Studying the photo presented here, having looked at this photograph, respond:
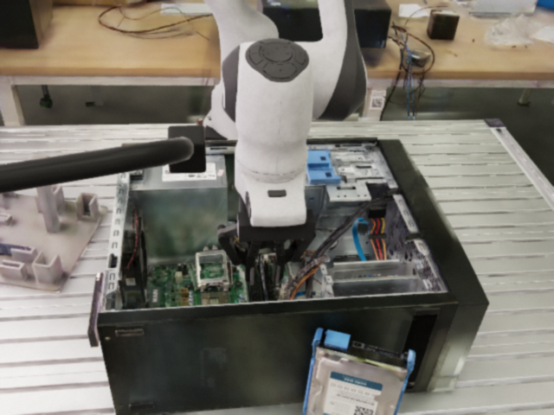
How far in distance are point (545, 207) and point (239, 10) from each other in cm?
68.6

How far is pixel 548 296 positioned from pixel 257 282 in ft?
1.531

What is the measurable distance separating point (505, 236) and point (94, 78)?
1.115 metres

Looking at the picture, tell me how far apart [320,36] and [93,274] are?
1.060 meters

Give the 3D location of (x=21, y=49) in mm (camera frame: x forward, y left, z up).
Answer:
(1586, 698, 431)

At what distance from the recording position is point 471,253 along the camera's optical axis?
1002mm

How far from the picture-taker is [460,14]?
199.3cm

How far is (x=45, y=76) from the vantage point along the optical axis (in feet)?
4.997

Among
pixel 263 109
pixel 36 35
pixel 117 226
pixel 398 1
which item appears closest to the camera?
pixel 263 109

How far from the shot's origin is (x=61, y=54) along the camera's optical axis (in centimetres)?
157.4

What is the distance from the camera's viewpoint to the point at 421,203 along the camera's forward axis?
2.672 feet

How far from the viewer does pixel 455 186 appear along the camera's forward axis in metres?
1.158

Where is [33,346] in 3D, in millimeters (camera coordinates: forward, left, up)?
(802, 336, -192)

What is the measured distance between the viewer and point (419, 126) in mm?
1335

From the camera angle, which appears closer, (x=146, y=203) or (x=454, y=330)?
(x=454, y=330)

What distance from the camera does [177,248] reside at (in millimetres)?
903

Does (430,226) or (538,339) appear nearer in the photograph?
(430,226)
